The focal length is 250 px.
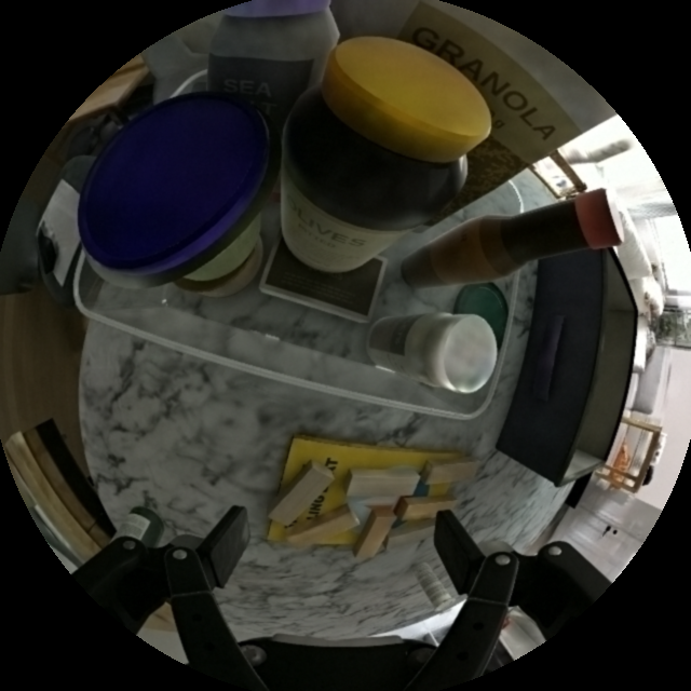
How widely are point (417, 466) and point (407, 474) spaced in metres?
0.02

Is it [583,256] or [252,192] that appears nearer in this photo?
[252,192]

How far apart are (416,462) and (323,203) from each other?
245 mm

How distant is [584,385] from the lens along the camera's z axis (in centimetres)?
17.1

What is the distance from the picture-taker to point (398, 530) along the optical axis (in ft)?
0.77

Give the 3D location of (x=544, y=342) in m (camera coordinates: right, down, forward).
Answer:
(0.240, -0.003, 0.229)

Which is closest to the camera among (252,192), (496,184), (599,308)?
(252,192)

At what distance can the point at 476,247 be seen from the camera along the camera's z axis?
114mm

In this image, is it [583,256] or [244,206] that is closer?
[244,206]

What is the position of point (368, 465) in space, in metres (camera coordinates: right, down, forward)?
(0.022, 0.116, 0.218)

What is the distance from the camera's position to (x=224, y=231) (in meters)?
0.07

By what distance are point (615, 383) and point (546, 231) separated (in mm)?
469

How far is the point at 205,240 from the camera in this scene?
0.06m

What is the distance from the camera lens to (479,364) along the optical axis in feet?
0.38

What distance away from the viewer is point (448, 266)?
0.14 metres

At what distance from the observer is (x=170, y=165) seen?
0.181 feet

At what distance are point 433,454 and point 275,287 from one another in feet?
0.73
